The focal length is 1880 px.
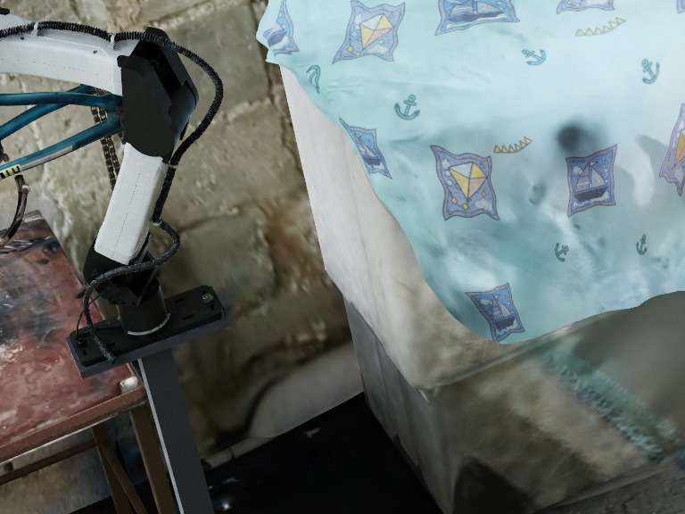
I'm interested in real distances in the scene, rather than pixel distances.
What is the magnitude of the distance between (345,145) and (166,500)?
618 mm

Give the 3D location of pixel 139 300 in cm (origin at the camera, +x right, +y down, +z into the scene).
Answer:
(-26.2, 5.6, 242.6)

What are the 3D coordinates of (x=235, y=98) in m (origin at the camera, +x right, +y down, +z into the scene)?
(-0.186, -0.274, 3.244)

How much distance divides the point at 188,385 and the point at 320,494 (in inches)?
12.71

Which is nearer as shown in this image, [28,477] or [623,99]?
[623,99]

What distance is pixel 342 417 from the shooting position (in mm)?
3682

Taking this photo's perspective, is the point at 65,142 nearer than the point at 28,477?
Yes

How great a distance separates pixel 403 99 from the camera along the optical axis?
2.841 m

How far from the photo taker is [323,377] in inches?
143.82

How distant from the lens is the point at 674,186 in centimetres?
300.2

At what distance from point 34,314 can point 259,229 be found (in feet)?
2.074

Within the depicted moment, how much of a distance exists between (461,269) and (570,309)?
22.6cm

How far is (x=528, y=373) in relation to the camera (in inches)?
126.23

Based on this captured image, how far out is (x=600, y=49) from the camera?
2.879 meters

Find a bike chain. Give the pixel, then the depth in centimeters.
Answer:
(109,157), 289.6 centimeters

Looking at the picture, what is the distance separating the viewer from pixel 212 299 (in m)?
2.511

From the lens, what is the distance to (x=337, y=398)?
3701 mm

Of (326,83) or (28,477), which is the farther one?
(28,477)
